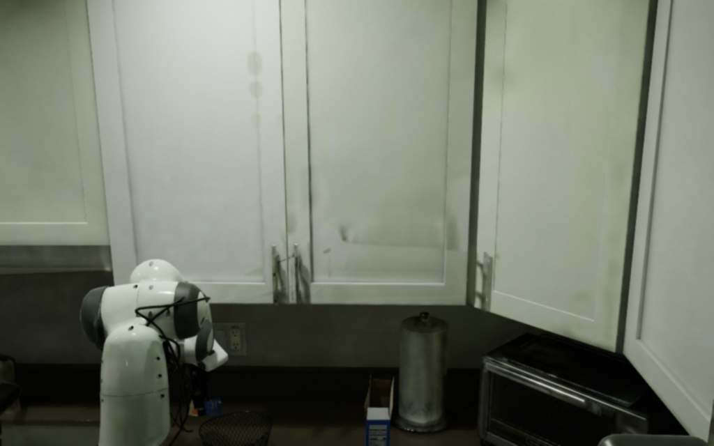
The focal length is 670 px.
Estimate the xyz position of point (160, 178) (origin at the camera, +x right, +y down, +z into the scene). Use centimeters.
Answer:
(-48.8, -11.0, 166.5)

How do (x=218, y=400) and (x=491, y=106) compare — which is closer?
(x=491, y=106)

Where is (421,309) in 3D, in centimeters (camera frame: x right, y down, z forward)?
(19.8, 26.4, 206.2)

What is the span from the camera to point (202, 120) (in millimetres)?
1625

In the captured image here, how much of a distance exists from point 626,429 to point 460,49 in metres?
0.96

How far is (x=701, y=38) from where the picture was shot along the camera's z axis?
3.583 feet

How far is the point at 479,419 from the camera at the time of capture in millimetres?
1858

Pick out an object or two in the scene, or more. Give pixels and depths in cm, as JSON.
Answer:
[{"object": "paper towel roll", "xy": [427, 376], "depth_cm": 190.8}, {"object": "blue box", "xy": [381, 389], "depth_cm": 176.3}]

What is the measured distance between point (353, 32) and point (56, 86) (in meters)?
0.73

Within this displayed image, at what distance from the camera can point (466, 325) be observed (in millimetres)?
2070

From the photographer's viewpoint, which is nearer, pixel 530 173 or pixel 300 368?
pixel 530 173

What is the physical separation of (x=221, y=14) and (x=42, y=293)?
1101 millimetres

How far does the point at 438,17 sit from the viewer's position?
1.54 meters

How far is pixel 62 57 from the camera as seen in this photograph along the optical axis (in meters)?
1.60

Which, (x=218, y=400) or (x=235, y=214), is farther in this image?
(x=218, y=400)

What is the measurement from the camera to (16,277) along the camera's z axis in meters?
2.08

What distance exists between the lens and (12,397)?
1.50m

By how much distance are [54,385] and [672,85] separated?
6.395 feet
